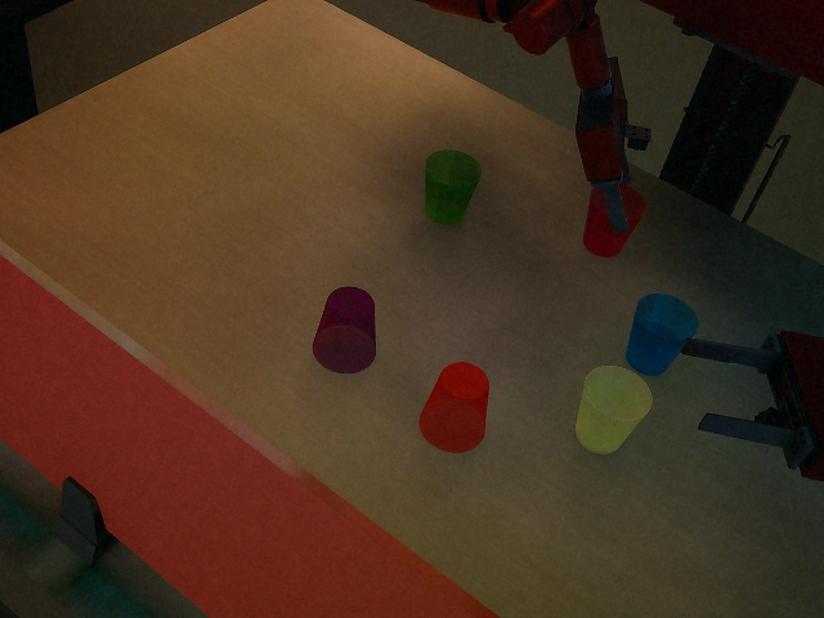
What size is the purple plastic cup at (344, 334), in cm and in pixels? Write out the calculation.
Physical span ≈ 10.1 cm
Opposite edges: (344, 287), (344, 373)
Span in pixels = 373 − 287 = 86 px
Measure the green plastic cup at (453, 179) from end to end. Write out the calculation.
Physical span ≈ 10.0 cm
Opposite edges: (453, 150), (453, 223)
Span in pixels = 223 − 150 = 73 px
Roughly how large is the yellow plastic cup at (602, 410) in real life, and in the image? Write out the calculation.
Physical span ≈ 9.9 cm
Opposite edges: (579, 440), (634, 373)
Span in pixels = √((634 − 579)² + (440 − 373)²) = 87 px
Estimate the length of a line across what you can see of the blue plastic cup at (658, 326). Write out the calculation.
Physical span ≈ 10.1 cm
Opposite edges: (629, 364), (680, 300)
Span in pixels = √((680 − 629)² + (364 − 300)²) = 82 px
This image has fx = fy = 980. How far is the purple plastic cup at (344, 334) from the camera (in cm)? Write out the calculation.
Depth = focal length × physical span ÷ span in pixels = 980 × 10.1 ÷ 86 = 115.1 cm
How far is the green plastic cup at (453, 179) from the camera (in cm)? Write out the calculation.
Depth = focal length × physical span ÷ span in pixels = 980 × 10.0 ÷ 73 = 134.2 cm
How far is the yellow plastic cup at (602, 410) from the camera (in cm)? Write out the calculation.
Depth = focal length × physical span ÷ span in pixels = 980 × 9.9 ÷ 87 = 111.5 cm
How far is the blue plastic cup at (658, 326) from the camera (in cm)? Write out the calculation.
Depth = focal length × physical span ÷ span in pixels = 980 × 10.1 ÷ 82 = 120.7 cm
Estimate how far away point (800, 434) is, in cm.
94.1
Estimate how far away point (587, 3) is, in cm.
111.7
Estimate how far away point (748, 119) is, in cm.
162.7
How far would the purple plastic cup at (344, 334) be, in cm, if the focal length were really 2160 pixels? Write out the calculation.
Depth = focal length × physical span ÷ span in pixels = 2160 × 10.1 ÷ 86 = 253.7 cm
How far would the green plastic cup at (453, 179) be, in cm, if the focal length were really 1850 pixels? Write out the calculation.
Depth = focal length × physical span ÷ span in pixels = 1850 × 10.0 ÷ 73 = 253.4 cm
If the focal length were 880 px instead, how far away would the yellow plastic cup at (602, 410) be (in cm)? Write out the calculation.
Depth = focal length × physical span ÷ span in pixels = 880 × 9.9 ÷ 87 = 100.1 cm
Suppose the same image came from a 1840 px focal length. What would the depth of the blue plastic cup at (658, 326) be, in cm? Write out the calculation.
Depth = focal length × physical span ÷ span in pixels = 1840 × 10.1 ÷ 82 = 226.6 cm
